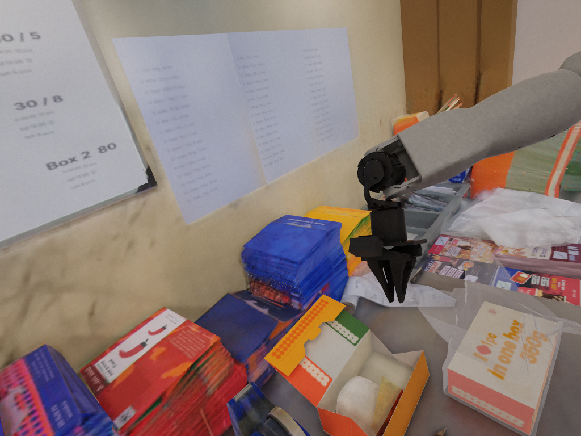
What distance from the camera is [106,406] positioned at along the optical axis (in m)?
0.413

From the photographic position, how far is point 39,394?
1.173ft

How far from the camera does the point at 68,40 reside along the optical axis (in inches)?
17.00

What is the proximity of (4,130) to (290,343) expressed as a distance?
0.504 m

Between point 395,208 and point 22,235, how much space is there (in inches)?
21.58

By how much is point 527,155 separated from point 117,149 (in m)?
1.145

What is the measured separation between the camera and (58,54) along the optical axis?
16.73 inches

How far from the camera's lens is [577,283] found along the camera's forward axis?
648mm

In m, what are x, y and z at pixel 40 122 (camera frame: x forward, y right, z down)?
(0.419, -0.346, -0.132)

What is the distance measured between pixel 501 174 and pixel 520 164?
0.201 ft

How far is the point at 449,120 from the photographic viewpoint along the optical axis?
48.2 centimetres

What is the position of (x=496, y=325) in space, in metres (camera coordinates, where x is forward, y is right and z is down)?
(0.502, 0.340, 0.178)

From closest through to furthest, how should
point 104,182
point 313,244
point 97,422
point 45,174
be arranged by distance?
point 97,422 < point 45,174 < point 104,182 < point 313,244

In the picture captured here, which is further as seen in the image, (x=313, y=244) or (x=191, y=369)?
(x=313, y=244)

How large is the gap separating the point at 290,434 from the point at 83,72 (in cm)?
57.2

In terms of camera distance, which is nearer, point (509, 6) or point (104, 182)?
point (104, 182)

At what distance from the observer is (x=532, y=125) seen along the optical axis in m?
0.465

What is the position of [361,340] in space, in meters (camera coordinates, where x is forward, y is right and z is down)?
(0.535, 0.125, 0.216)

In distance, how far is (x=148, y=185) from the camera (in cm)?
53.3

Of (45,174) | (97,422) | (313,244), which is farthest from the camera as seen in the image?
(313,244)

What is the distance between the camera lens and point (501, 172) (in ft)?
3.409

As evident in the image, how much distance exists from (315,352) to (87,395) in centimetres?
32.0

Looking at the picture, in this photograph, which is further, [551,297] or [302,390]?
[551,297]
